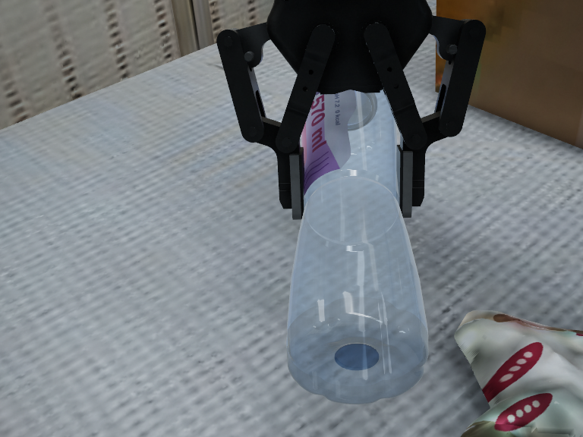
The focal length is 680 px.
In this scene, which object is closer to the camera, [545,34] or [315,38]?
[315,38]

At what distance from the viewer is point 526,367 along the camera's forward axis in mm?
329

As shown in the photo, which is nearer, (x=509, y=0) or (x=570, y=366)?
(x=570, y=366)

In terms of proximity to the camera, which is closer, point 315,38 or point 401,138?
point 315,38

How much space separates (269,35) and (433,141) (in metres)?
0.102

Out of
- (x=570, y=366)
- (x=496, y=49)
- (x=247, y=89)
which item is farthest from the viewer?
(x=496, y=49)

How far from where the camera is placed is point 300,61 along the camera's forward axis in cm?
34.6

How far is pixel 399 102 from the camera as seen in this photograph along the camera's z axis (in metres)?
0.344

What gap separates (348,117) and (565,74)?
0.722 feet

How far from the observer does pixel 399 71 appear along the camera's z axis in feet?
1.112

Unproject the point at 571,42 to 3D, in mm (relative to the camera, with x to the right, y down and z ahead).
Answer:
(206, -130, 497)

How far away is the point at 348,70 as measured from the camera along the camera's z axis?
1.135ft

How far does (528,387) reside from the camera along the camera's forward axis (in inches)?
12.64

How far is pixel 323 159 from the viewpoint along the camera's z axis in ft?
1.219

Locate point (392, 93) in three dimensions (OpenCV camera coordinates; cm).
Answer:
(5.1, -6.3, 34.2)

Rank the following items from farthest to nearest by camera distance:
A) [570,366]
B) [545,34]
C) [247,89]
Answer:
[545,34] → [247,89] → [570,366]

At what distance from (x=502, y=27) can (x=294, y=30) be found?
264mm

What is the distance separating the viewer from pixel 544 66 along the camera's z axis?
0.524 meters

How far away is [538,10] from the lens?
507mm

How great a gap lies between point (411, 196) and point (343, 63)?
3.13 inches

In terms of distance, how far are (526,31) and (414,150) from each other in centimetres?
22.8

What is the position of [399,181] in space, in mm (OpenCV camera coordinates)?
(58, -20, 364)

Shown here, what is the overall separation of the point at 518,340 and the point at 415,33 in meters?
0.163
